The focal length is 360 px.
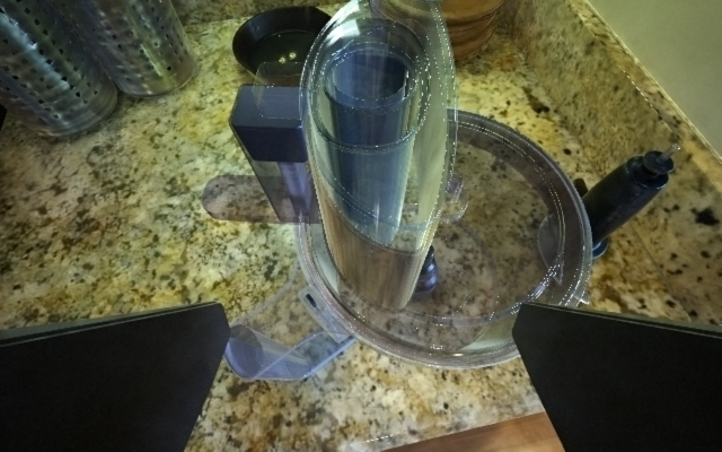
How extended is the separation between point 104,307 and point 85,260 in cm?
6.5

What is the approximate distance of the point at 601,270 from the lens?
38.0 centimetres

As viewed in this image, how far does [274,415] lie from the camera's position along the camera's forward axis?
1.053ft

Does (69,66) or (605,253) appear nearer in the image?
(605,253)

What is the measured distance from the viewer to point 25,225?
415mm

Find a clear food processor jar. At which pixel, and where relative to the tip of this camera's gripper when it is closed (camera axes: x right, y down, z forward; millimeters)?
(301, 315), offset (-39, 32, 128)

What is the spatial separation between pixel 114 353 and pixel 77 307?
1.357 feet

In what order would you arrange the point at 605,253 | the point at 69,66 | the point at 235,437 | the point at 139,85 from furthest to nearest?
the point at 139,85 > the point at 69,66 > the point at 605,253 > the point at 235,437

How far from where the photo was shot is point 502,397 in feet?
1.068

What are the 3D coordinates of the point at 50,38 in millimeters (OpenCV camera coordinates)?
(-343, -206, 395)

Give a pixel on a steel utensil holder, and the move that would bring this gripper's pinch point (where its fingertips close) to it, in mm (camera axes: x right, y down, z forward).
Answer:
[85,112], offset (-356, -168, 369)

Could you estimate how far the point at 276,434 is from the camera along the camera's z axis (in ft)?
1.030

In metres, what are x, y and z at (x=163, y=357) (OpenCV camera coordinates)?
(-0.035, 0.023, 0.063)

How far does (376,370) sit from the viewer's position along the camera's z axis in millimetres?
337

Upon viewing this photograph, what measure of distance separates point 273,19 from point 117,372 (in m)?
0.613

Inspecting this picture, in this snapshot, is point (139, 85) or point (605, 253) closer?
point (605, 253)

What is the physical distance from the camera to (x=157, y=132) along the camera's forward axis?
1.568 ft

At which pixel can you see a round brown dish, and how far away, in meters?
[467, 55], 0.525 meters

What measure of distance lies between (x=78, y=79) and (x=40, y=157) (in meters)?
0.116

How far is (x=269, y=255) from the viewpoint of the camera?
0.393m
